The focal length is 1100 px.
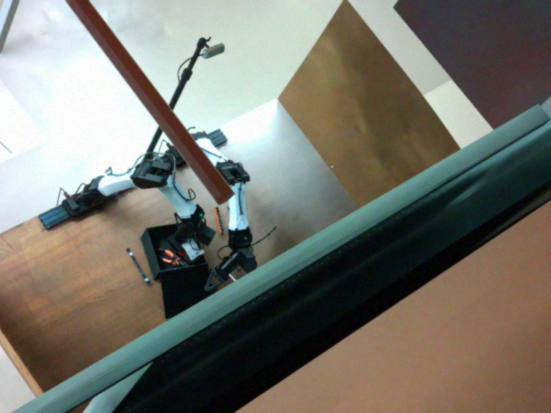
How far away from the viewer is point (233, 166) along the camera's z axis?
4.156 m

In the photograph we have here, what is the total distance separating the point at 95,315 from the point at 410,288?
170.6cm

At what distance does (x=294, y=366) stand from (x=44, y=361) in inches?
48.72

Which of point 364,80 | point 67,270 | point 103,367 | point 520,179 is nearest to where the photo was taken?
point 103,367

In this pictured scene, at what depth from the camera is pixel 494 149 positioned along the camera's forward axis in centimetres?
329.3

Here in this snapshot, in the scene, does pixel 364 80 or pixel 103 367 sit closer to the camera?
pixel 103 367

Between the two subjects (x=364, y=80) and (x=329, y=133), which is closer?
(x=364, y=80)

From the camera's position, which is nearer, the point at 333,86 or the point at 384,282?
the point at 384,282

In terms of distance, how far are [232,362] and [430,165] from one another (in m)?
1.147

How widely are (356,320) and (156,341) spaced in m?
2.167

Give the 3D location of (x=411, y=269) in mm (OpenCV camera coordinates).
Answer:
(515, 241, 4195)

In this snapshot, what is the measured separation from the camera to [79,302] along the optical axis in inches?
157.78

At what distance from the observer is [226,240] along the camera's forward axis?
4373 millimetres

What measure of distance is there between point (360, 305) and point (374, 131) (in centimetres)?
75.1

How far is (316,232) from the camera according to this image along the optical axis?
4.557m

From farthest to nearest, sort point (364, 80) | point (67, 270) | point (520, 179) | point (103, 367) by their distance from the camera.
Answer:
point (520, 179) → point (364, 80) → point (67, 270) → point (103, 367)

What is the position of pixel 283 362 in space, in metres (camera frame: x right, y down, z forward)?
(0.031, 0.587, 4.150)

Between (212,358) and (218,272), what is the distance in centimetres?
51.7

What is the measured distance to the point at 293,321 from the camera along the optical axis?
389.1 cm

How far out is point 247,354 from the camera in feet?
12.334

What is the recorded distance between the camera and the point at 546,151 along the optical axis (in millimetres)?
4770

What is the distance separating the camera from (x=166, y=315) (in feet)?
13.481

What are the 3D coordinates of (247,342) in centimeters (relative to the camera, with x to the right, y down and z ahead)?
(-9.7, 46.7, 378.2)
